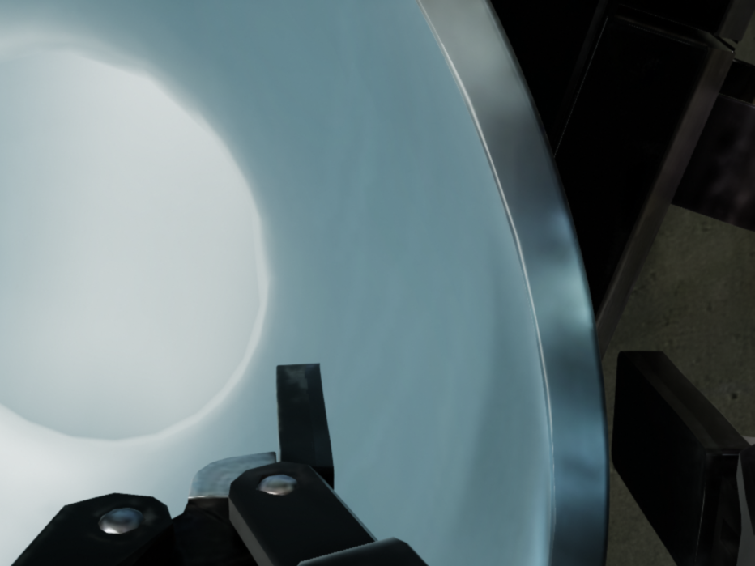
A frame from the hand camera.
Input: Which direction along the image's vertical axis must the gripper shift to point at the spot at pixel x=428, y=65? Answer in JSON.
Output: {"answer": "up"}
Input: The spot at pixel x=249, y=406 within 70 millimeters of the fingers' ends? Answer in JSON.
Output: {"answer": false}
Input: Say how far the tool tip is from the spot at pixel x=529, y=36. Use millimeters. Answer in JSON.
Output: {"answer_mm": 104}
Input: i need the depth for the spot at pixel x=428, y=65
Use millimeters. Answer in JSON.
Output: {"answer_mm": 169}
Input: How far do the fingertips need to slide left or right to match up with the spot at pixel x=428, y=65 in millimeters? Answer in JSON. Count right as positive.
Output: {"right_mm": -5}
